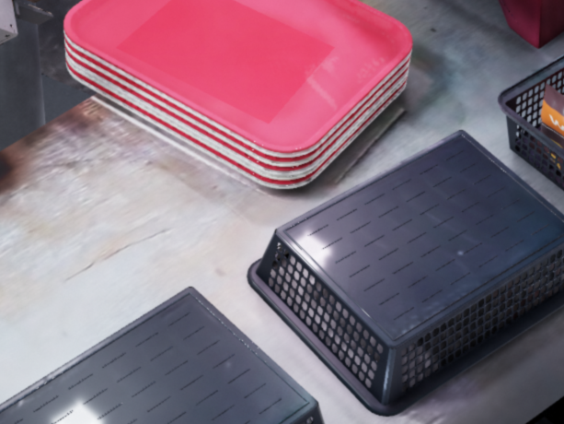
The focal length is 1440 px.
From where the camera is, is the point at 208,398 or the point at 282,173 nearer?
the point at 208,398

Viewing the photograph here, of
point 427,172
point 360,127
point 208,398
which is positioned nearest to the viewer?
point 208,398

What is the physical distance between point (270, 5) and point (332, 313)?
59.0 centimetres

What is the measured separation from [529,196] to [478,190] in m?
0.07

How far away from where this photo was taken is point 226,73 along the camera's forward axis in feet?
6.82

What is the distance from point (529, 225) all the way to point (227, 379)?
47.0 cm

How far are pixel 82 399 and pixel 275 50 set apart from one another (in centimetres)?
68.4

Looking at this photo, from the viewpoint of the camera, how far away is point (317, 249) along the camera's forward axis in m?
1.83

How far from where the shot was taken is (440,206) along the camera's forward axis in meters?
1.90

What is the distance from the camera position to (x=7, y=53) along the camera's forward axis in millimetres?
2430

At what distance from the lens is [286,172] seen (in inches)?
78.23

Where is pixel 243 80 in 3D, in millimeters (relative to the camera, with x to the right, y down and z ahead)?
(-56, -189, 2070)

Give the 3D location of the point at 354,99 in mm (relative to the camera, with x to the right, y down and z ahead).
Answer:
(103, -159, 2030)

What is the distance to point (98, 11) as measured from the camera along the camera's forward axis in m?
2.15

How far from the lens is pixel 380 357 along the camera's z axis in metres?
1.75

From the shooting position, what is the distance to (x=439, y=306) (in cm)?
178.1

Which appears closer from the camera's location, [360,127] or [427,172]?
[427,172]
